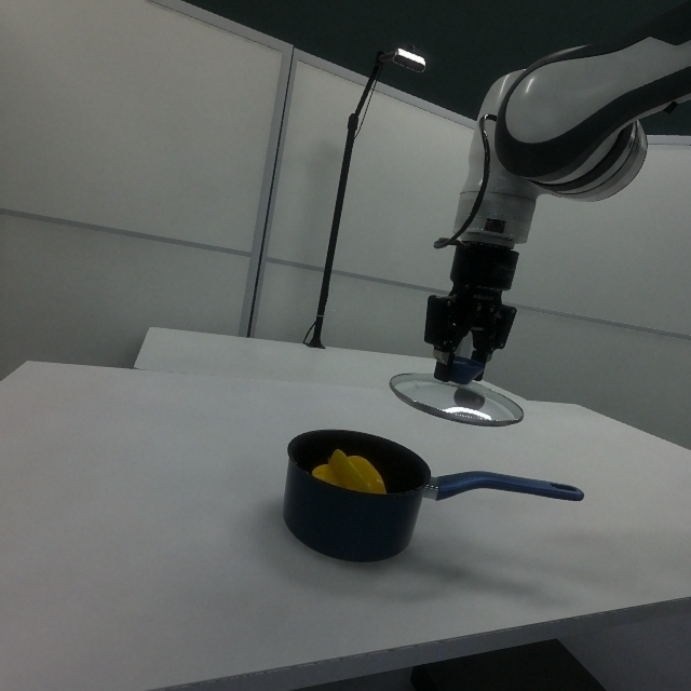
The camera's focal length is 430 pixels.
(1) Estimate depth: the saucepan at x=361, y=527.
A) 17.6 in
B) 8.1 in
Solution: A
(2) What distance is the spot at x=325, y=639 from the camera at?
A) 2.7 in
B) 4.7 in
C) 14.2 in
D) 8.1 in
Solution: C
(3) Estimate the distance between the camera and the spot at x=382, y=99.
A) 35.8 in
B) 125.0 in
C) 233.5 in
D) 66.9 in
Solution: D
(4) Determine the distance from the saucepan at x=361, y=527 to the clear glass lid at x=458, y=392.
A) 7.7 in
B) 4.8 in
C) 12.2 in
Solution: A
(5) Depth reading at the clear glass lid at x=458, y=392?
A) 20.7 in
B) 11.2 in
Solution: A
